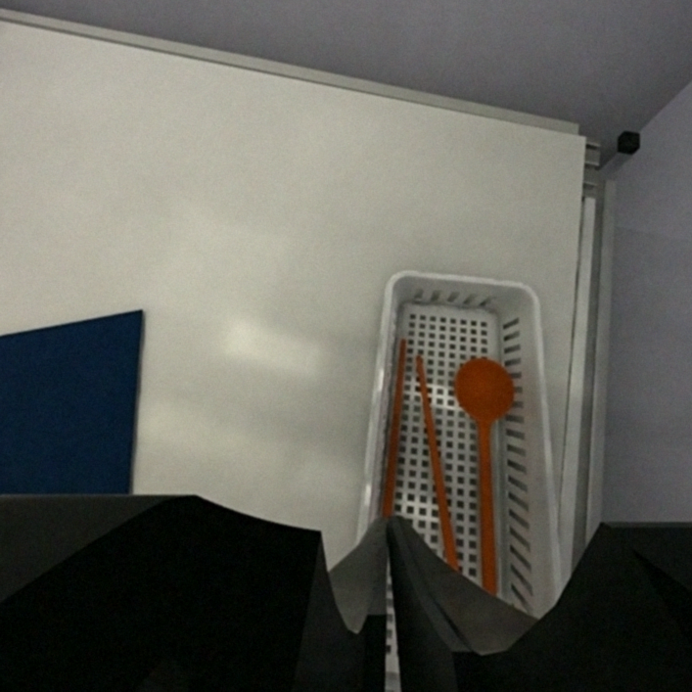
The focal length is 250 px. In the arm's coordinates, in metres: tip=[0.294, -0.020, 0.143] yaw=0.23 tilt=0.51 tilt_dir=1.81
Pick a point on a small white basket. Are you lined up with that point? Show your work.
Small white basket: at (403, 301)
Spot straight below the gripper: (383, 450)
Error right in the image ≈ 0.020 m
Error up in the image ≈ 0.116 m
Image right, in the arm's axes = (cos(yaw), sin(yaw)) = (cos(0.23), sin(0.23)) = (0.974, 0.228)
Image up, in the arm's axes = (-sin(yaw), cos(yaw)) = (-0.228, 0.974)
Move = error right × image right + error up × image up = 0.020 × (0.974, 0.228) + 0.116 × (-0.228, 0.974) = (-0.007, 0.118) m
New position = tip + move = (0.294, -0.020) + (-0.007, 0.118) = (0.287, 0.098) m
Length of the move = √((-0.007)² + 0.118²) = 0.118 m
Lined up (within 0.02 m)? 0.118 ≥ 0.02, so no
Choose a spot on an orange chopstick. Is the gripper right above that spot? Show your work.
Orange chopstick: at (437, 472)
Spot straight below the gripper: (383, 450)
Error right in the image ≈ 0.037 m
Error up in the image ≈ -0.013 m
Image right, in the arm's axes = (cos(yaw), sin(yaw)) = (cos(0.23), sin(0.23)) = (0.974, 0.228)
Image up, in the arm's axes = (-sin(yaw), cos(yaw)) = (-0.228, 0.974)
Move = error right × image right + error up × image up = 0.037 × (0.974, 0.228) + (-0.013) × (-0.228, 0.974) = (0.039, -0.004) m
New position = tip + move = (0.294, -0.020) + (0.039, -0.004) = (0.333, -0.024) m
Length of the move = √(0.039² + (-0.004)²) = 0.039 m
Lined up (within 0.02 m)? 0.039 ≥ 0.02, so no
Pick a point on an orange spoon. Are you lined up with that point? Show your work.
Orange spoon: at (491, 382)
Spot straight below the gripper: (383, 450)
Error right in the image ≈ 0.084 m
Error up in the image ≈ 0.047 m
Image right, in the arm's axes = (cos(yaw), sin(yaw)) = (cos(0.23), sin(0.23)) = (0.974, 0.228)
Image up, in the arm's axes = (-sin(yaw), cos(yaw)) = (-0.228, 0.974)
Move = error right × image right + error up × image up = 0.084 × (0.974, 0.228) + 0.047 × (-0.228, 0.974) = (0.071, 0.065) m
New position = tip + move = (0.294, -0.020) + (0.071, 0.065) = (0.365, 0.045) m
Length of the move = √(0.071² + 0.065²) = 0.096 m
Lined up (within 0.02 m)? 0.096 ≥ 0.02, so no
